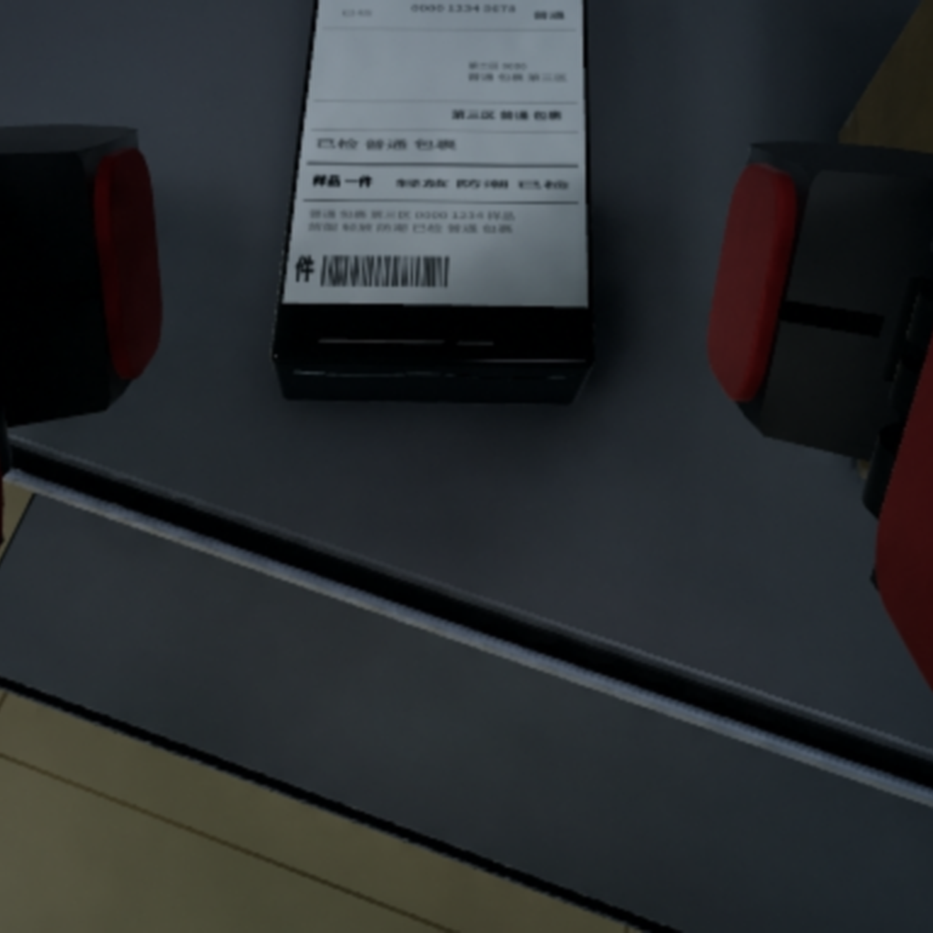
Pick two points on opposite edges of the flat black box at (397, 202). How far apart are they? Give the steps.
Real size ~ 8.1 cm
Opposite edges: (289, 202), (589, 202)
Size in the image = 589 - 289 = 300 px
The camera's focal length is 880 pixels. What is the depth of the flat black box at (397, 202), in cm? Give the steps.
Distance from the camera = focal length * real size / size in the image = 880 * 8.1 / 300 = 23.8 cm
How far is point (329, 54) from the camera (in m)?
0.257
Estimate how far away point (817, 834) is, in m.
0.630
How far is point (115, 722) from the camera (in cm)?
68.3
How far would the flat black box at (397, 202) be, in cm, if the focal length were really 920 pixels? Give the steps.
Distance from the camera = focal length * real size / size in the image = 920 * 8.1 / 300 = 24.8 cm
